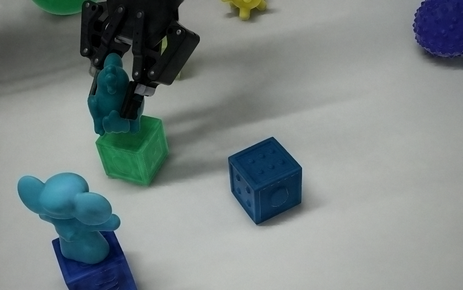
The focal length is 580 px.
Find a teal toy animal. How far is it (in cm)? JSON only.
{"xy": [100, 110], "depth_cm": 57.6}
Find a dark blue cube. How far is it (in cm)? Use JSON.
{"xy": [258, 186], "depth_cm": 55.1}
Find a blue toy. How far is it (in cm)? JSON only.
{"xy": [59, 195], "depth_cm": 45.5}
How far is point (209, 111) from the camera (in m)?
0.717
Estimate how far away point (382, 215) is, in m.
0.582
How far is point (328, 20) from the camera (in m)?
0.839
